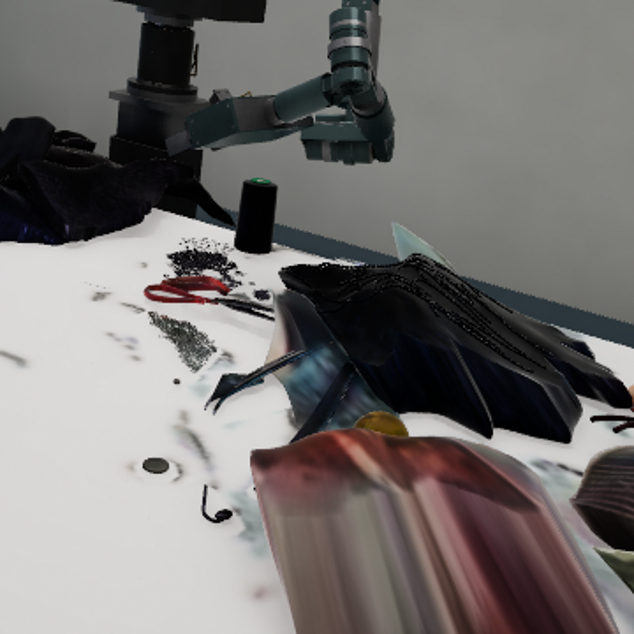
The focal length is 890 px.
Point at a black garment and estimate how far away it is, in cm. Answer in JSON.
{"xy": [37, 180], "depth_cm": 128.9}
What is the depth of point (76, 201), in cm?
131.5
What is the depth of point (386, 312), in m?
1.007
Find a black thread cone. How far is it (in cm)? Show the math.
Position in the image: (256, 231)
Endpoints: (252, 253), (259, 178)
Size in the image = sqrt((259 - 252)**2 + (253 - 178)**2) = 75 px
True size ~ 11.4 cm
Distance = focal length * true size / size in the image = 890 * 11.4 / 75 = 135.3 cm
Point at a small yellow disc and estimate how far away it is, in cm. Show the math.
Position in the image: (377, 420)
Endpoints: (359, 417), (406, 427)
Size in the image = sqrt((406 - 359)**2 + (427 - 417)**2) = 48 px
True size ~ 4.1 cm
Distance = focal length * true size / size in the image = 890 * 4.1 / 48 = 76.0 cm
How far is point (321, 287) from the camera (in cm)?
110.8
